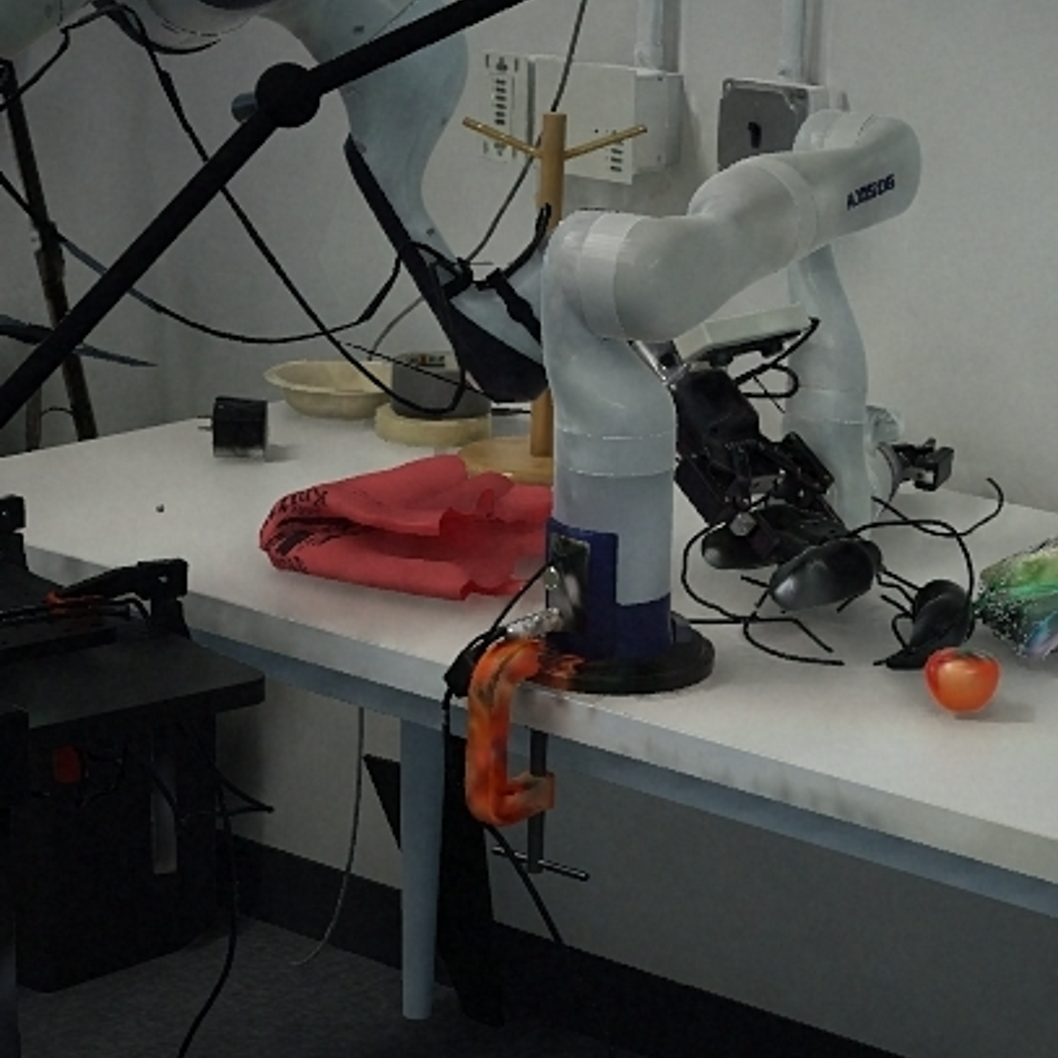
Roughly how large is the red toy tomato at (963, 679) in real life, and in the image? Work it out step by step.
True size: about 5.4 cm
Endpoints: (925, 679), (997, 679)
Apparent size = 997 - 925 = 72 px
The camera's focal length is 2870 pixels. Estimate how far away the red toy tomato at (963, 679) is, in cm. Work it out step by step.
Depth = focal length * true size / apparent size = 2870 * 5.4 / 72 = 215.3 cm
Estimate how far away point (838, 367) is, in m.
2.489
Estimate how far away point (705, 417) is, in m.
2.359
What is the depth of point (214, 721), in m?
3.437
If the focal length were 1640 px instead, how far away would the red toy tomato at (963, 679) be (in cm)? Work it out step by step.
Depth = focal length * true size / apparent size = 1640 * 5.4 / 72 = 123.0 cm
